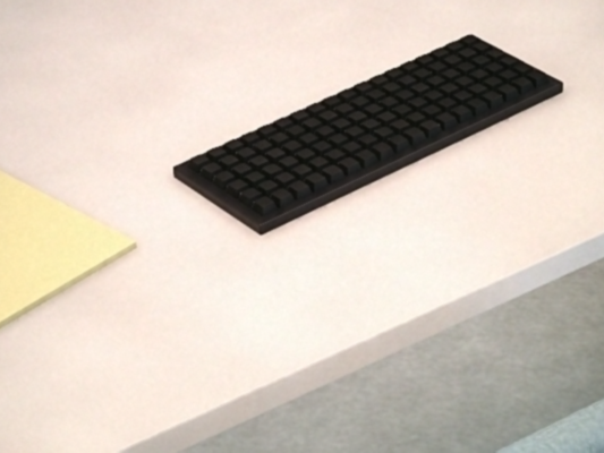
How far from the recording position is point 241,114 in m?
2.180

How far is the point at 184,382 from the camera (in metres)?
1.839

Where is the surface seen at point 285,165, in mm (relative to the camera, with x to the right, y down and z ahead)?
(-15, -54, 2065)

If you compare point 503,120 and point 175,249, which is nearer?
point 175,249

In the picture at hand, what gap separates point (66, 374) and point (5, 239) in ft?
0.656

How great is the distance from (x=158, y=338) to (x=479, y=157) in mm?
378

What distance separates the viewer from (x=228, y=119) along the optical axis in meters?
2.174

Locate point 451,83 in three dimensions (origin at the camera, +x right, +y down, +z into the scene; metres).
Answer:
(0.140, -0.135, 2.181)

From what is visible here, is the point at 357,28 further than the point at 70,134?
Yes

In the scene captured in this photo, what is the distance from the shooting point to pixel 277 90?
2216mm

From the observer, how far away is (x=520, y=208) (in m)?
2.023

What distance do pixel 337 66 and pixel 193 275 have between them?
0.370 m

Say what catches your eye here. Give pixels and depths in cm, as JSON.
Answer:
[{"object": "computer keyboard", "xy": [316, 146], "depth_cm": 208.9}]

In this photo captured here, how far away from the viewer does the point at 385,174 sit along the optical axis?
2.075 metres

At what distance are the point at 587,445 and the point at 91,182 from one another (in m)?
0.611

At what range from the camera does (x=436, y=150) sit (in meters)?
2.105

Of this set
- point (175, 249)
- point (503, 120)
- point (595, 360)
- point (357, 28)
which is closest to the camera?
point (175, 249)

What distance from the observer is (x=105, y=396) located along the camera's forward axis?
1828 millimetres
